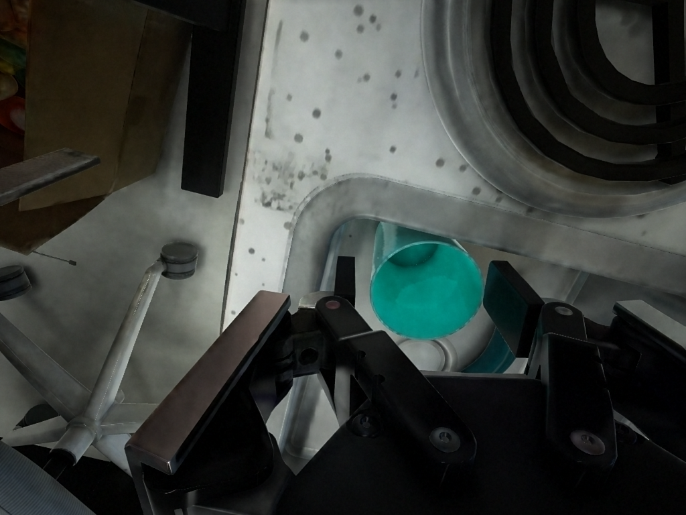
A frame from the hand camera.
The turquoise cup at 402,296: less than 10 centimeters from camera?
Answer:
No.
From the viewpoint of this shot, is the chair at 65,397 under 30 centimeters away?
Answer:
No.
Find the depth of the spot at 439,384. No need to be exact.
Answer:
9 centimeters.
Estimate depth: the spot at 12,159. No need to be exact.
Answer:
55 centimeters.
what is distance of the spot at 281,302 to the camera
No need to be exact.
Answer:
11 centimeters.
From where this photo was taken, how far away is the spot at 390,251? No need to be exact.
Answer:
16 centimeters.
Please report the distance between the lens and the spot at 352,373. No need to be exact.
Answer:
10 centimeters.
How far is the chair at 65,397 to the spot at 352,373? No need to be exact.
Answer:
84 centimeters.
